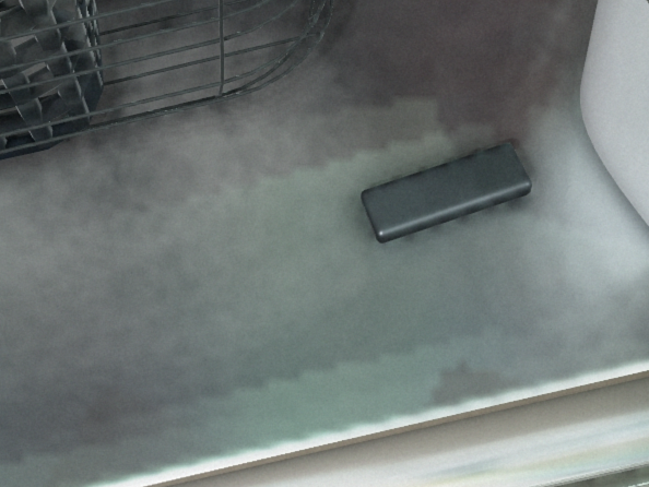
- distance camera to the dark grey basket at (31,7): 17.5 cm
- the dark grey bar at (386,205) distance from lens: 20.5 cm
- straight-line distance the dark grey basket at (31,7) to the dark grey bar at (386,205): 9.6 cm
- distance between point (636,163) and point (337,208): 7.6 cm
